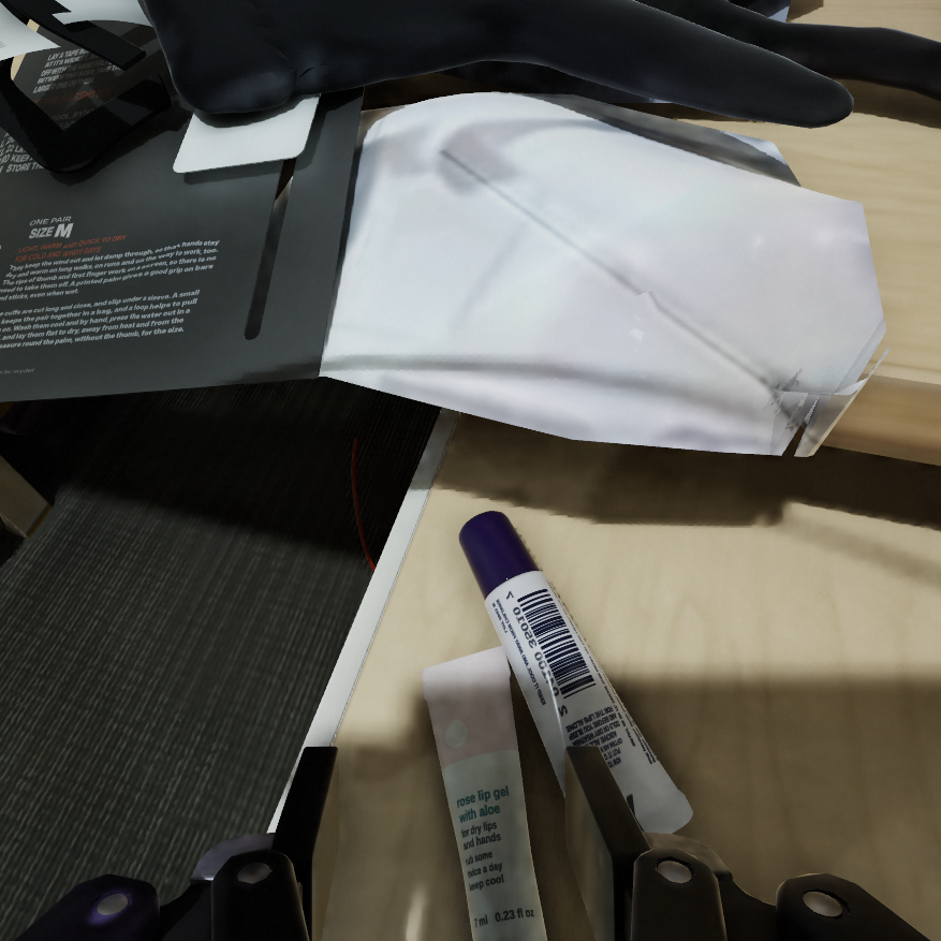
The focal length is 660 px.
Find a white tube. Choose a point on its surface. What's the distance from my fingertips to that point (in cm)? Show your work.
Where the fingertips would meet: at (451, 785), depth ≈ 14.3 cm
White tube: at (478, 770), depth ≈ 15.0 cm
Forward = object depth - fingertip depth = 15.0 - 14.3 = 0.7 cm
Right of the fingertips ≈ 0.6 cm
Down from the fingertips ≈ 0.0 cm
Total distance = sqrt(forward^2 + right^2 + down^2) = sqrt(0.7^2 + 0.6^2 + 0.0^2) = 0.9 cm
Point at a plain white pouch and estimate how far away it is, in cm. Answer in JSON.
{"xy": [518, 219], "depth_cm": 14.5}
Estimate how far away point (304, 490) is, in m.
1.028
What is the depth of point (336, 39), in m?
0.169
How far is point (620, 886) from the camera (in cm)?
10.4
